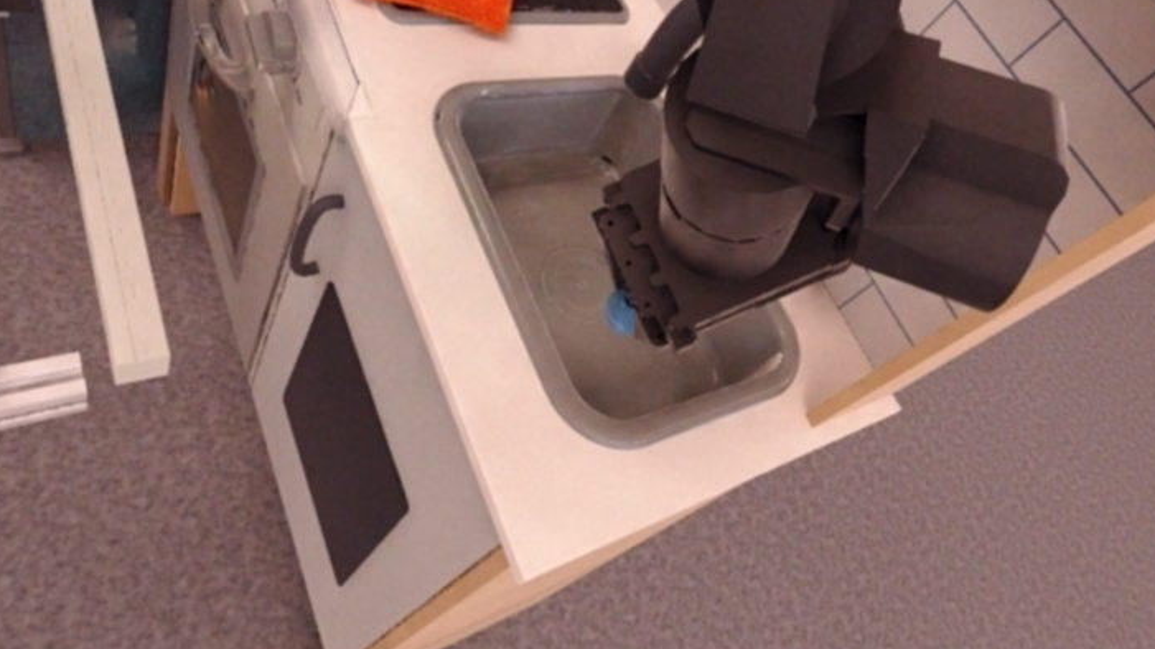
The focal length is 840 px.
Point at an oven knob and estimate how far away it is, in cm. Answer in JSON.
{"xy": [282, 56], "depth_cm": 54.0}
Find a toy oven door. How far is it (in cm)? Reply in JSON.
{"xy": [254, 242], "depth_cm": 69.3}
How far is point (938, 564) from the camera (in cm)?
131.4
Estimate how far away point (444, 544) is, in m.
0.461
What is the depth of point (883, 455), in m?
1.389
